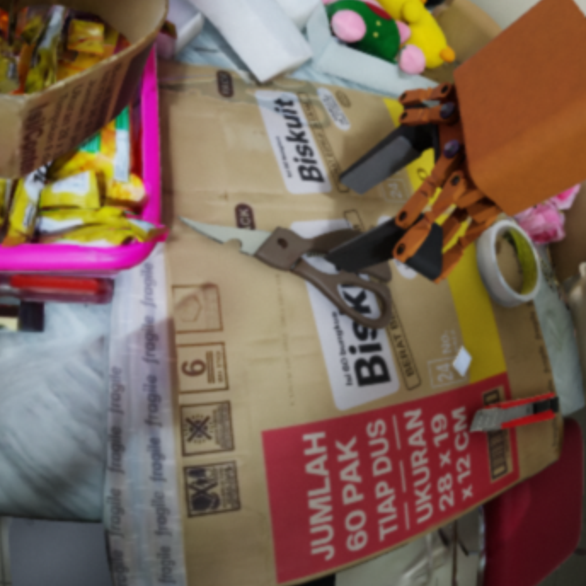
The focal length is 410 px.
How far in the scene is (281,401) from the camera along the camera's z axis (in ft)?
0.980

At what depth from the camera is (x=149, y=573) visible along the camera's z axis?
8.67 inches

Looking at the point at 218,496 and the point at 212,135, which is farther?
the point at 212,135

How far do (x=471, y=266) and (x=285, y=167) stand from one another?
23.0 centimetres

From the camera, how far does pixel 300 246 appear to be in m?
0.331

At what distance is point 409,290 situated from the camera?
38.2 cm

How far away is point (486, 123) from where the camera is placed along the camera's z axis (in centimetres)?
16.1

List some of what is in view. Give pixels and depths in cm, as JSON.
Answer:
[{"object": "brown scissors", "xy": [275, 244], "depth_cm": 32.1}, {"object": "red chair", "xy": [511, 554], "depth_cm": 68.5}]

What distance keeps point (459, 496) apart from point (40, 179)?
16.48 inches

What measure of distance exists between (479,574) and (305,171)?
91.7cm

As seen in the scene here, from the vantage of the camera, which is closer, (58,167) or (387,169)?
(58,167)

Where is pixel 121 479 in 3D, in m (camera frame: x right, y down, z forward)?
(-0.104, 0.126, 0.235)

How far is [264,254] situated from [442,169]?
163 millimetres

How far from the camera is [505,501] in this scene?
0.717 metres

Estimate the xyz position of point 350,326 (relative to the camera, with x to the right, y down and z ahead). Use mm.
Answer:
(48, 28, 343)

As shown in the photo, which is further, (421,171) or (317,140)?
(421,171)

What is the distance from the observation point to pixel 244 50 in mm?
342

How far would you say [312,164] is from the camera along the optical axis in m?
0.382
